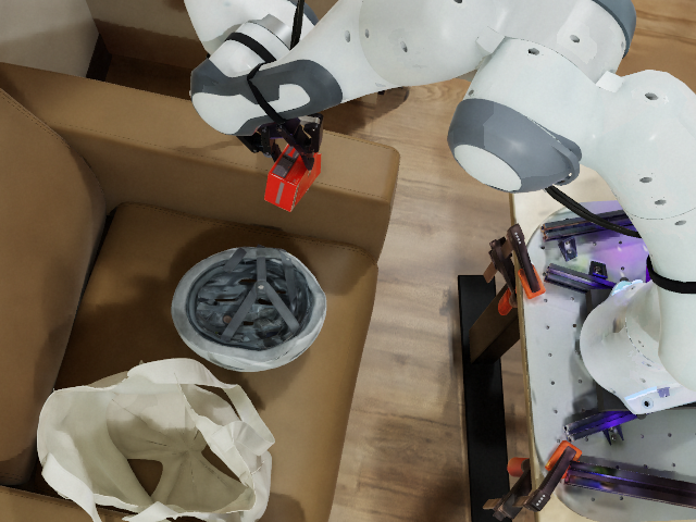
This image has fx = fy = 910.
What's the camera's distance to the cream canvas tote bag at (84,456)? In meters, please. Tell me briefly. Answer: About 1.36 metres.
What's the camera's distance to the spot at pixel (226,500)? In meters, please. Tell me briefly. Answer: About 1.52 metres.
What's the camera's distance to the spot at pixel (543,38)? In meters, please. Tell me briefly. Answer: About 0.78 metres.
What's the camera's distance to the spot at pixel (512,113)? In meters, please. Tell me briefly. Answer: About 0.77 metres.
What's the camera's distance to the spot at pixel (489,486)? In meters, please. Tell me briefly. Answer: About 1.95 metres.
